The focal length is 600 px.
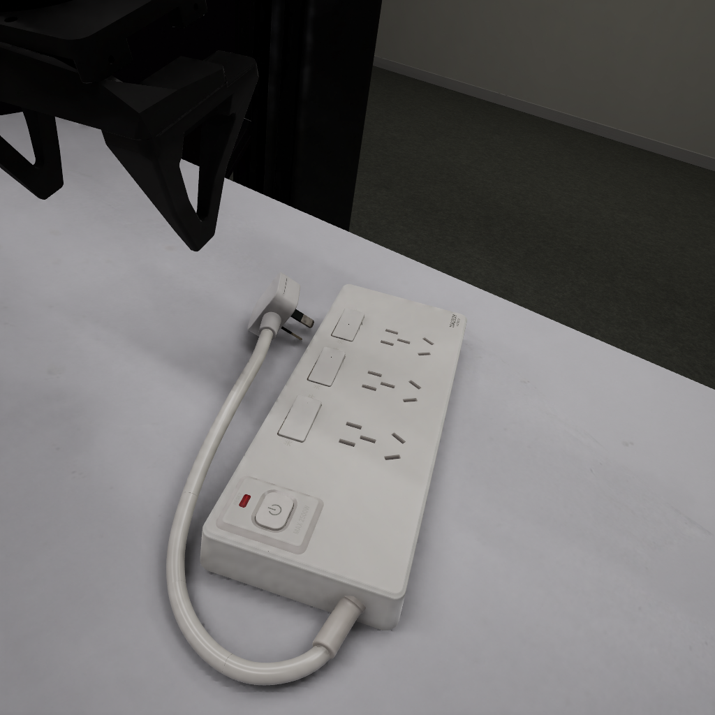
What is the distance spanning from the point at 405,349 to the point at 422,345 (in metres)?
0.013

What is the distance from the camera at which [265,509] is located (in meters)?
0.253

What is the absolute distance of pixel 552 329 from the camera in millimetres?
447

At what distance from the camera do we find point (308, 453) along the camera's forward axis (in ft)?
0.934

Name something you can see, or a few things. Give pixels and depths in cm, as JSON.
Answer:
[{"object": "white power cord", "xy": [302, 665], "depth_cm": 22.3}, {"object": "white power strip", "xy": [352, 521], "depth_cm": 25.8}]

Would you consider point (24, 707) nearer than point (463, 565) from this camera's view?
Yes

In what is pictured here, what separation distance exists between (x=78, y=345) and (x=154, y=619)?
18.8 cm

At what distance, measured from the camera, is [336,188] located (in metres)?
0.792

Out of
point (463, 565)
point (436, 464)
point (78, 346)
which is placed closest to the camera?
point (463, 565)

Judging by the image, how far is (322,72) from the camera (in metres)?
0.682

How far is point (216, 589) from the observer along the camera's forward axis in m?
0.253

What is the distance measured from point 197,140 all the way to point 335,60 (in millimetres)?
1480

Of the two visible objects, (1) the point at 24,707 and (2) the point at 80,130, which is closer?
(1) the point at 24,707

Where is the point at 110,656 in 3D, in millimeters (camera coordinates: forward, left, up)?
(226, 94, -113)

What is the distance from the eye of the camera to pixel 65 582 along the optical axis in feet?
0.808

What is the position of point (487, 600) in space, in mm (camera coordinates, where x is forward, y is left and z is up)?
(265, -58, -108)

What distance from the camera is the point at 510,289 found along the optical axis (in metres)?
1.803

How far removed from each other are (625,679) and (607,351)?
0.242m
